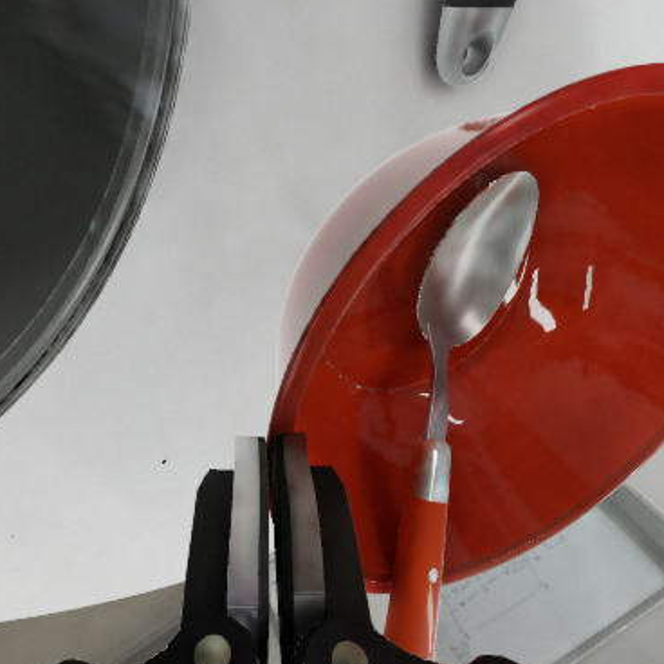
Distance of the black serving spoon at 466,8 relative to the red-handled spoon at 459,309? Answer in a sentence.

The segment joining the red-handled spoon at 459,309 and the black serving spoon at 466,8 has a length of 4.8 inches.

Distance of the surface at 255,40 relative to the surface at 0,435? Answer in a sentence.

The segment joining the surface at 0,435 and the surface at 255,40 has a length of 8.5 inches.

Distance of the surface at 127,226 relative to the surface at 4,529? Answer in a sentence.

The segment joining the surface at 4,529 and the surface at 127,226 has a length of 10.5 inches.

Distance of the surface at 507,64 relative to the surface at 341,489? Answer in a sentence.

The segment joining the surface at 341,489 and the surface at 507,64 has a length of 8.9 inches.

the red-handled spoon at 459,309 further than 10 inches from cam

No.

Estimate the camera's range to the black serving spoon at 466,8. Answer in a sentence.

The black serving spoon at 466,8 appears at a camera distance of 7.9 inches.

